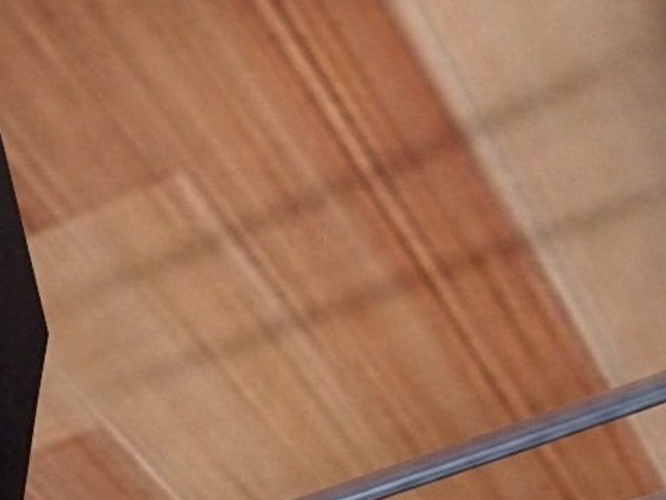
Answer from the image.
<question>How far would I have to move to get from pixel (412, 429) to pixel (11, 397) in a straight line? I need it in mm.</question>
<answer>95</answer>
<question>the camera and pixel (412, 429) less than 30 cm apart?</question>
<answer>Yep.</answer>
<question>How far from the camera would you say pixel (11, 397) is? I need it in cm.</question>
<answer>9.6</answer>
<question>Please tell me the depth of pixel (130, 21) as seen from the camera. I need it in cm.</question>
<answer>14.3</answer>
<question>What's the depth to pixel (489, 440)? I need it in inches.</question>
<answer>5.3</answer>
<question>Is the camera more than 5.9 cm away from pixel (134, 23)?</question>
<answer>Yep.</answer>
